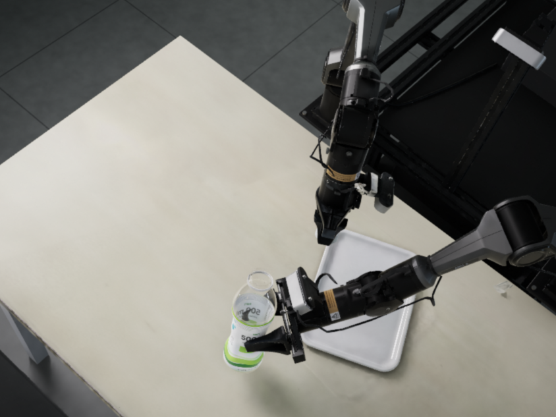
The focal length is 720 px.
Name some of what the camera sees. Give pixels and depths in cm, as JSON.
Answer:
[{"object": "clear bottle", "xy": [261, 302], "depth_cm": 112.3}]

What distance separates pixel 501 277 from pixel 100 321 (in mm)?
793

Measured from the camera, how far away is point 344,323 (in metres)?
1.355

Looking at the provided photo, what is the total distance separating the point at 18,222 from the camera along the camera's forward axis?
1.391m

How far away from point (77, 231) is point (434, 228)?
722 millimetres

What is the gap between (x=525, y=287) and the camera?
1.790m

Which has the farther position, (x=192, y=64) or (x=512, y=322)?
(x=192, y=64)

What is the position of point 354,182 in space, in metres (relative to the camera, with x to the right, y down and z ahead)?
(0.122, -0.041, 1.137)

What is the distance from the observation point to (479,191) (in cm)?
156.2

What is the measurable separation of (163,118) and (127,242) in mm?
308

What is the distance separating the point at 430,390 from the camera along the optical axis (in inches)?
51.54

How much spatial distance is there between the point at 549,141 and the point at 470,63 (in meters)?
0.276

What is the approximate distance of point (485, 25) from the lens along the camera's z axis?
183.1 centimetres

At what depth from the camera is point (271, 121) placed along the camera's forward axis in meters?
1.585

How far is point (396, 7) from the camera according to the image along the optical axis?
114.5 centimetres

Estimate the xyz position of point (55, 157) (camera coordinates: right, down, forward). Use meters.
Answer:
(-0.457, -0.105, 1.477)

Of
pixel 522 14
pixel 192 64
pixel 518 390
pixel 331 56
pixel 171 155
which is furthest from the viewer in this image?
pixel 522 14

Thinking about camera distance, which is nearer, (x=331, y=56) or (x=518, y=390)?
(x=518, y=390)
